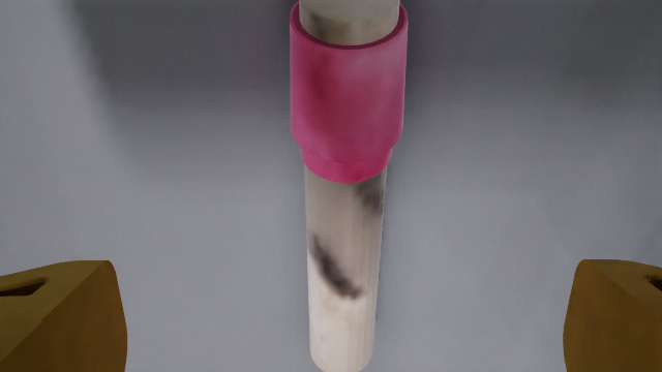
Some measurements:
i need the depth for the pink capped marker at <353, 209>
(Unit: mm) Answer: 124
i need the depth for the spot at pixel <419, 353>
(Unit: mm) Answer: 187
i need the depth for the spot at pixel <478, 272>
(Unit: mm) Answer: 161
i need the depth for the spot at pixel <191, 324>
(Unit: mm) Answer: 176
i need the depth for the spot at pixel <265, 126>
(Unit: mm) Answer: 128
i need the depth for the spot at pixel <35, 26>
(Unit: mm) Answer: 113
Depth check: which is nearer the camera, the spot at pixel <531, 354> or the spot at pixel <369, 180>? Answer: spot at pixel <369, 180>
